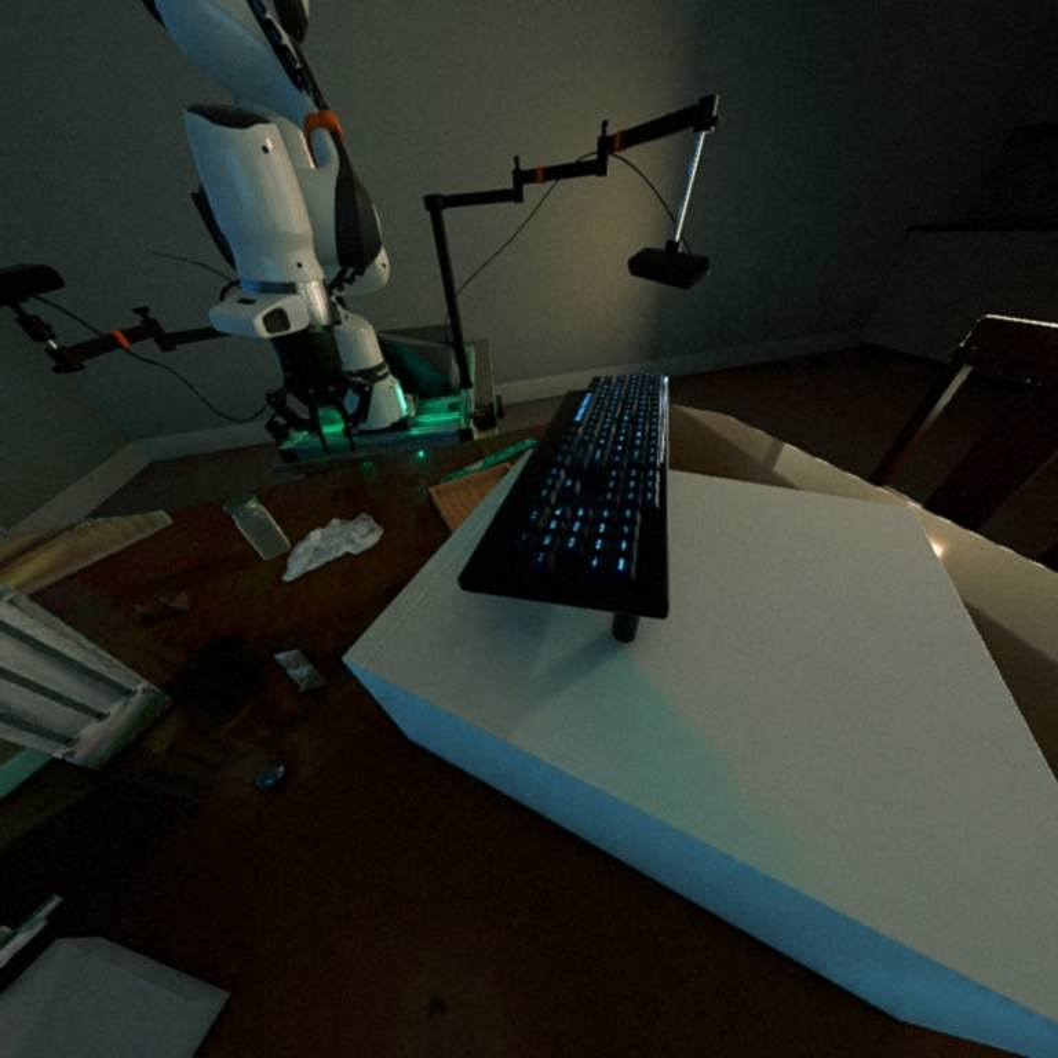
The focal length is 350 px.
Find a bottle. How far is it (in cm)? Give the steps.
Position in the image: (269, 546)
Opposite edges: (247, 512), (278, 554)
Span in pixels = sqrt((278 - 247)^2 + (554 - 512)^2) = 52 px
Actual span: about 8.7 cm
Distance = focal length * actual span / span in pixels = 350 * 8.7 / 52 = 58.6 cm
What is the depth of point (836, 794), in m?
0.176
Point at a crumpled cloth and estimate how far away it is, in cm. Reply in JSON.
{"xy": [364, 535], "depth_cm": 61.4}
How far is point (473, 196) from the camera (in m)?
0.815
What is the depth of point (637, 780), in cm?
18.7
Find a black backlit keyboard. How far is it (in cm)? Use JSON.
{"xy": [575, 550], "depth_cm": 22.7}
